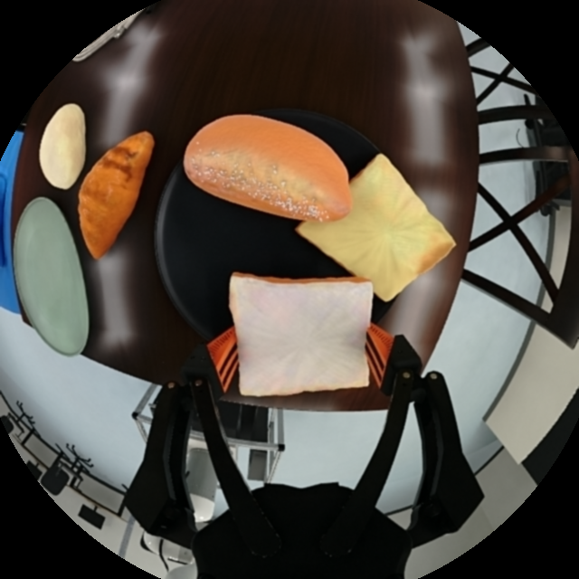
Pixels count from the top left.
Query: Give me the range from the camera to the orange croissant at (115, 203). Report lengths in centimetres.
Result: 14.9 cm from the camera.
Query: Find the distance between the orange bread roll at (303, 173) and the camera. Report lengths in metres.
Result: Somewhere near 0.120 m.
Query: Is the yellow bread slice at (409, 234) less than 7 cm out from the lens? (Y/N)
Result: N
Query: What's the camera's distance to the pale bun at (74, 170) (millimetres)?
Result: It's roughly 139 mm from the lens.
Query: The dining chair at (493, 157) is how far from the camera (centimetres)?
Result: It's roughly 29.3 cm from the lens.
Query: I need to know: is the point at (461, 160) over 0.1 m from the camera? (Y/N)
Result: Y
